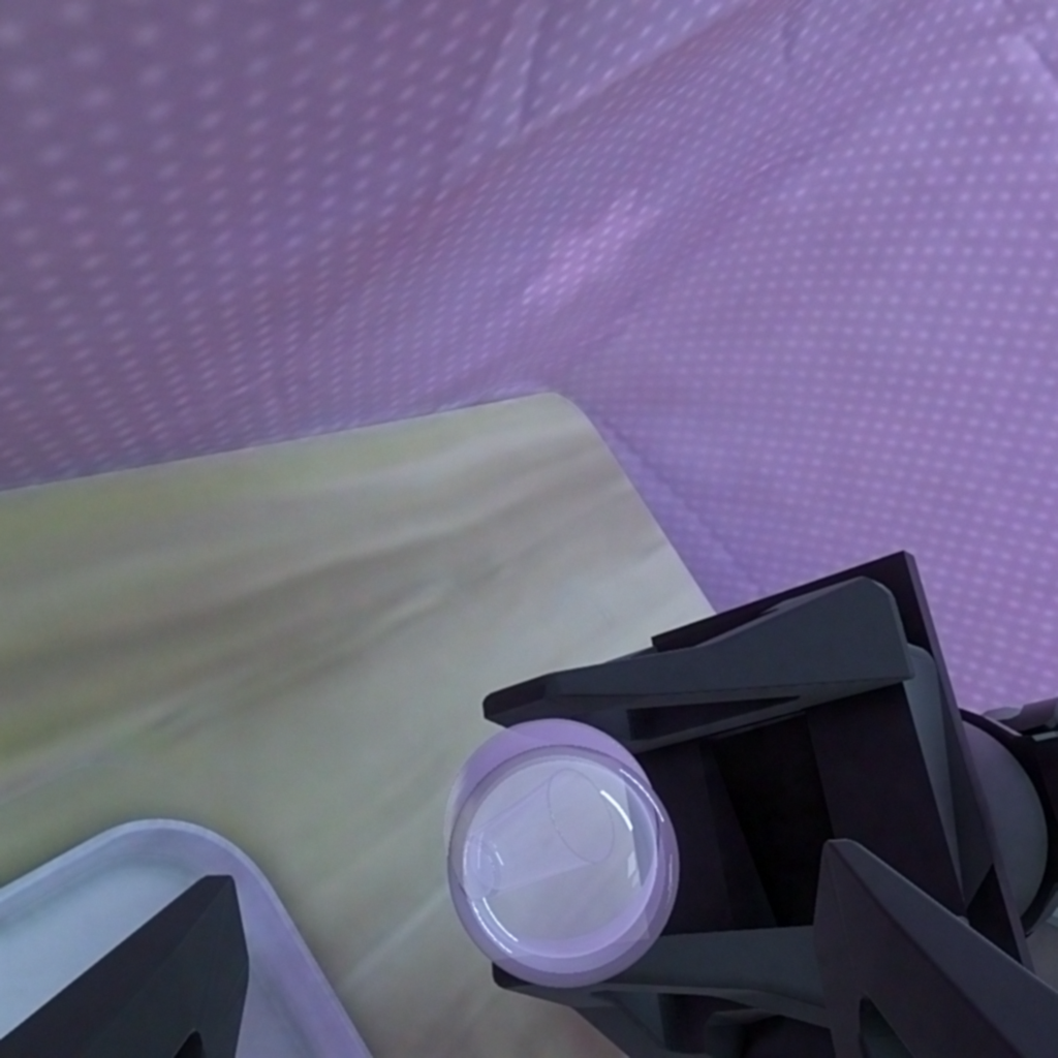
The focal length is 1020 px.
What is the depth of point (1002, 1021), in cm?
6.8
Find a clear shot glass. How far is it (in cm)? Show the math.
Position in the image: (530, 810)
Endpoints: (447, 867), (675, 838)
Span in the image = sqrt((675 - 447)^2 + (867 - 838)^2) = 230 px
Actual span ≈ 2.3 cm
Depth = focal length * actual span / span in the image = 1020 * 2.3 / 230 = 10.2 cm
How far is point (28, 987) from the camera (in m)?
0.24
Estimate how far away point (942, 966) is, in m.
0.08
